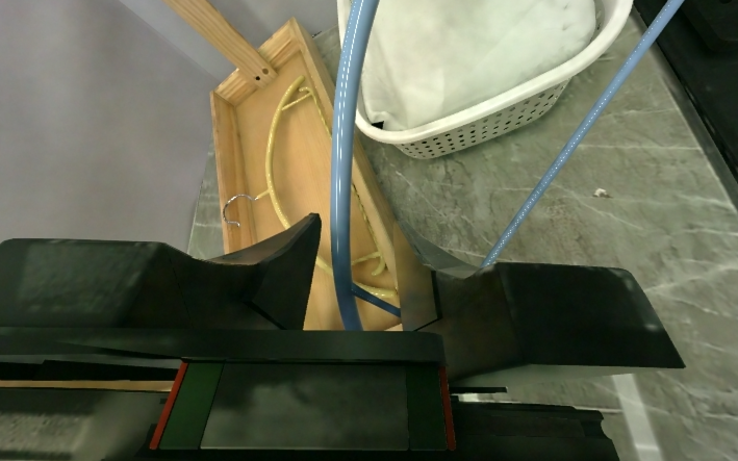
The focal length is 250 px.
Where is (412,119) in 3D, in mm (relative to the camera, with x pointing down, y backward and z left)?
(-109, -244, -43)

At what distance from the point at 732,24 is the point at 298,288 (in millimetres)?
382

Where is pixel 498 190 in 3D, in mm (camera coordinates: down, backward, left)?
(-43, -268, -138)

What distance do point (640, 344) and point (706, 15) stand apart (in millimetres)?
357

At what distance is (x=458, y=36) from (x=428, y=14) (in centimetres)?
5.6

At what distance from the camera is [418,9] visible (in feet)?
0.866

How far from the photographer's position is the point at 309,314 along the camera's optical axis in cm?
32.8

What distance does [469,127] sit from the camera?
249 mm

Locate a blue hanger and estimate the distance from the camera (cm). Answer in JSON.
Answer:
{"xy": [341, 264], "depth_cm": 13.6}

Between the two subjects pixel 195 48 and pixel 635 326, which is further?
pixel 195 48

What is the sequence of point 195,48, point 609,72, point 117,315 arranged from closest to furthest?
point 117,315, point 609,72, point 195,48

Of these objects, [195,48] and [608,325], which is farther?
[195,48]

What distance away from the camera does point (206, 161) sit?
0.557 meters

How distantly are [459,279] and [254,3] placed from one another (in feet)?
2.086

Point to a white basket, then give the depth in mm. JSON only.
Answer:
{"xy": [610, 2], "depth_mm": 185}

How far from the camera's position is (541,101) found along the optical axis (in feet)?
0.745

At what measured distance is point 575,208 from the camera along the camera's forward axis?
0.765ft

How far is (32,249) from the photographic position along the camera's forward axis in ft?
0.113

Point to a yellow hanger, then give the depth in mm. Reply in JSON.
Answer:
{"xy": [271, 173], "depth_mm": 385}

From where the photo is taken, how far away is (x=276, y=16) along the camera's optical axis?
1.582ft
